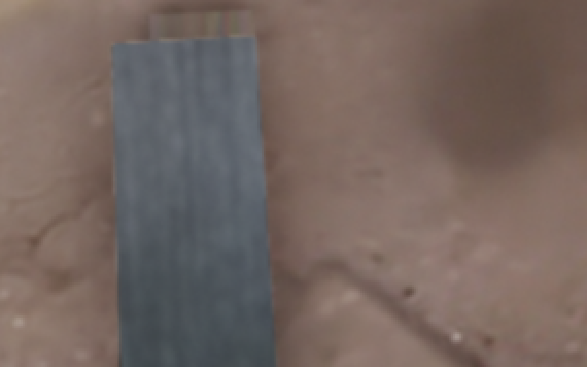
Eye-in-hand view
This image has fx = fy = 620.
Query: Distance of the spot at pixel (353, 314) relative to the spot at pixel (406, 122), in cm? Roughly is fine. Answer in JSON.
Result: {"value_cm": 5}
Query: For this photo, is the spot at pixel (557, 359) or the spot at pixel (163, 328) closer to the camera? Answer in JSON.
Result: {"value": "spot at pixel (163, 328)"}
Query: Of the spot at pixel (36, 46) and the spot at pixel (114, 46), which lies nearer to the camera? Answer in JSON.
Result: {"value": "spot at pixel (114, 46)"}
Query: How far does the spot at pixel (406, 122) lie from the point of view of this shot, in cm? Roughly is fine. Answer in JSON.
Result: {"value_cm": 15}
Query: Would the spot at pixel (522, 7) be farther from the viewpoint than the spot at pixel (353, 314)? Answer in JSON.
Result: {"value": true}
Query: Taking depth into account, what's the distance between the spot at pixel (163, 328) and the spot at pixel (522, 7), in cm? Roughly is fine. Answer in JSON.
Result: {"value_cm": 12}
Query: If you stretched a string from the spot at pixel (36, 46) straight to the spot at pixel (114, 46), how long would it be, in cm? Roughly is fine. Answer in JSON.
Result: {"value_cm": 5}
